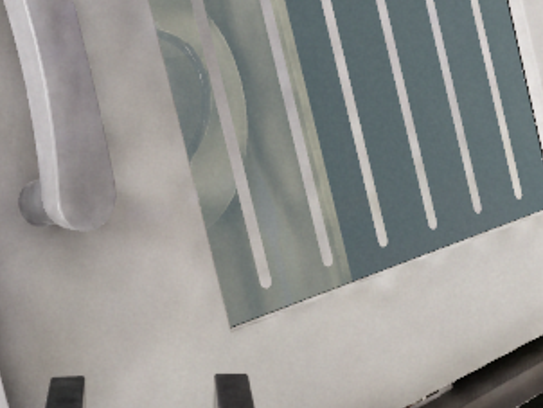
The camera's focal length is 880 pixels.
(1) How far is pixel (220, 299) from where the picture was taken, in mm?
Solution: Its depth is about 278 mm.
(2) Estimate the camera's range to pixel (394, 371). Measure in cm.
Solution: Looks like 32.8 cm.
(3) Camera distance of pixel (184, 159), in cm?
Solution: It's 27.7 cm away.
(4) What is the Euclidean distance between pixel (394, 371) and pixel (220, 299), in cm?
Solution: Estimated: 8.4 cm.
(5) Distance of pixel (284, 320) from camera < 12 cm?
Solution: No
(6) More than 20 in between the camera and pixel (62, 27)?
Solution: No
